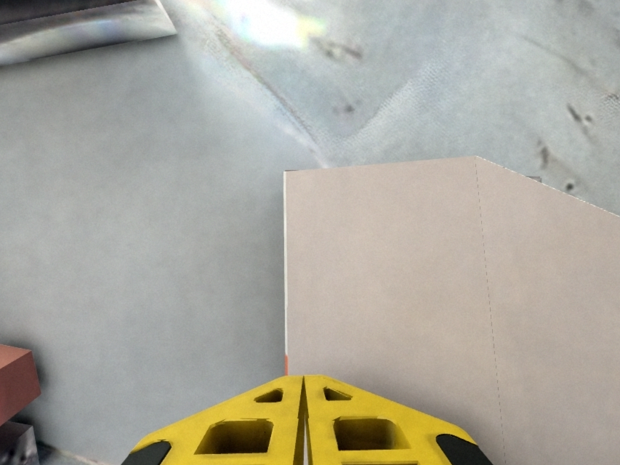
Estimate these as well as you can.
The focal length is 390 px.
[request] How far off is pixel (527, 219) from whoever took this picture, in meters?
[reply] about 0.064 meters
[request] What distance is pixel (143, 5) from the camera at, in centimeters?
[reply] about 14.5 centimeters
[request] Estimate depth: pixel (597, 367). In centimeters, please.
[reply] about 5.7 centimeters
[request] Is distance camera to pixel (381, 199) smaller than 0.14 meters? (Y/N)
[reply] Y
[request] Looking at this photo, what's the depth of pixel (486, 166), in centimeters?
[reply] about 7.0 centimeters
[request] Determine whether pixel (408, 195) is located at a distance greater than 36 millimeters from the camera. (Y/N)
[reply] Y
